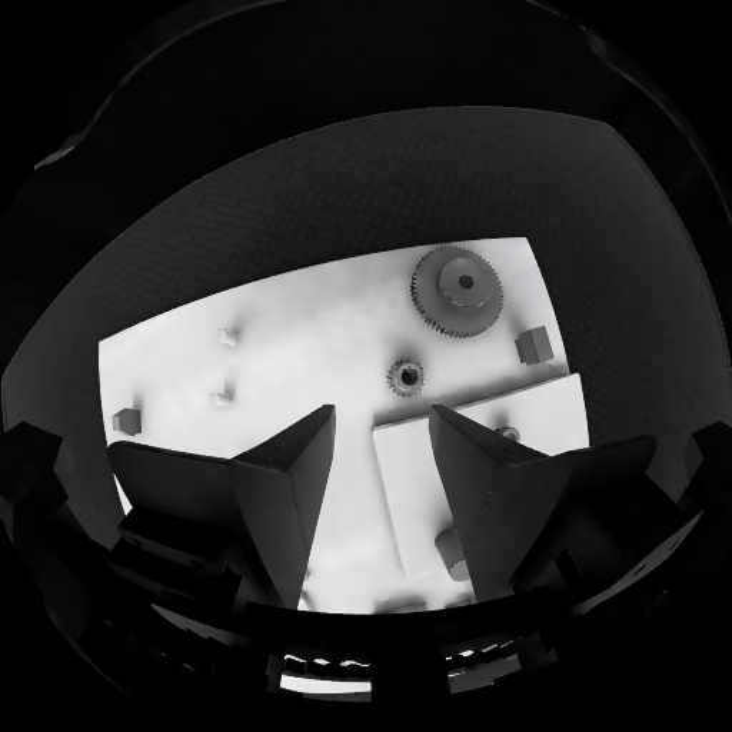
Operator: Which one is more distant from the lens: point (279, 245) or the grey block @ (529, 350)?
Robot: Point (279, 245) is more distant.
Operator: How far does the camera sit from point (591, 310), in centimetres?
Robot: Roughly 18.3 cm.
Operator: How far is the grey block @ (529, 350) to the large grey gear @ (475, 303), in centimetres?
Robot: About 4.6 cm apart.
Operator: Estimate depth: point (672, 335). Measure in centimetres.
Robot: Around 18.1 cm.
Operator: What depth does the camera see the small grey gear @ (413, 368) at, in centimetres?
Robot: Roughly 15.1 cm from the viewpoint.
